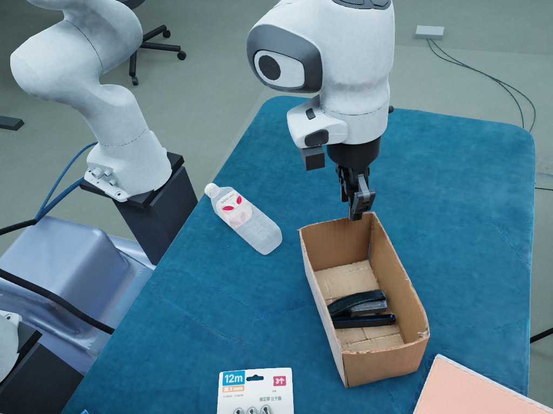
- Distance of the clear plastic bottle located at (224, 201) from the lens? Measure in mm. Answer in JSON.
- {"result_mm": 889}
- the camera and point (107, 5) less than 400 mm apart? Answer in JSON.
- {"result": false}
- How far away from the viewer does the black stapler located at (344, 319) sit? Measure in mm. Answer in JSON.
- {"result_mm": 715}
